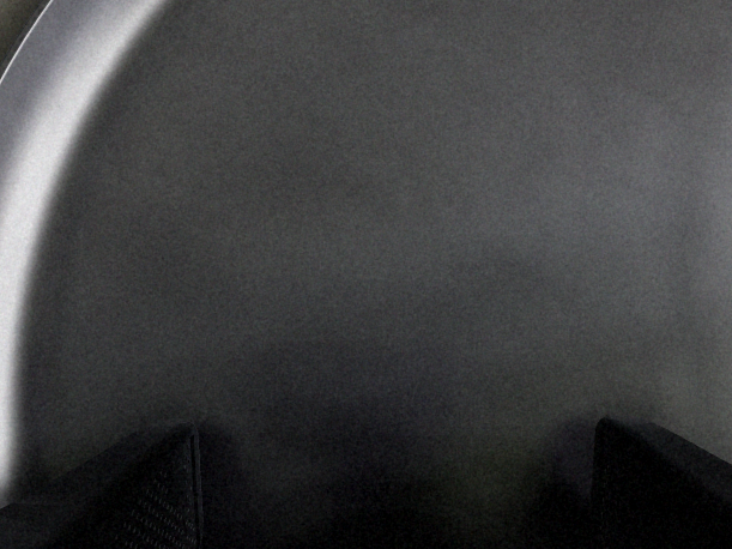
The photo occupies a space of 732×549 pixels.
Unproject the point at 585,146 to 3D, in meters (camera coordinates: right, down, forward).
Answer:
(0.042, -0.025, 0.132)

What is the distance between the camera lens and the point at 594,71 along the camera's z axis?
13.6cm

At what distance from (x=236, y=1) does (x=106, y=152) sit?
0.041m

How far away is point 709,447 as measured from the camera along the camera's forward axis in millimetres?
120

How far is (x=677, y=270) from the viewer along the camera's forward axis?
12.7 cm

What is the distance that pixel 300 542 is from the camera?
0.383 feet

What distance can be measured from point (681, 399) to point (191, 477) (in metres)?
0.084

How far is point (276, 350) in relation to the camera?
0.406ft

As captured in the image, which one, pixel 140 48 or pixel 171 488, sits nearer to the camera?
pixel 171 488

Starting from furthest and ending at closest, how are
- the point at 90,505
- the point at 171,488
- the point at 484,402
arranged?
the point at 484,402 → the point at 171,488 → the point at 90,505

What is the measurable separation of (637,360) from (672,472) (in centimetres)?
4.0

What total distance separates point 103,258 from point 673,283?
0.343 feet

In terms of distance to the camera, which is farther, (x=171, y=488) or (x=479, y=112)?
(x=479, y=112)

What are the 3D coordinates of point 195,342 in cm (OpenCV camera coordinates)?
(-3.0, 1.2, 12.4)

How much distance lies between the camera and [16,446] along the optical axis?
118 millimetres

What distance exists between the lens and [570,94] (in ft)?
0.443

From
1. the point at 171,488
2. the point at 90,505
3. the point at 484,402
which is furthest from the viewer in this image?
the point at 484,402

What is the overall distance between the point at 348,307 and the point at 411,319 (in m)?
0.012

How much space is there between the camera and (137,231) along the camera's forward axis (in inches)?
5.08

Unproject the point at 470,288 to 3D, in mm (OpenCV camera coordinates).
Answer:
(19, 2, 126)

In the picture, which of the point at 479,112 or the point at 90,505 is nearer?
the point at 90,505

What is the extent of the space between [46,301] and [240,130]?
1.86 inches

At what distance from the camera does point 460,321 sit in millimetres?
125
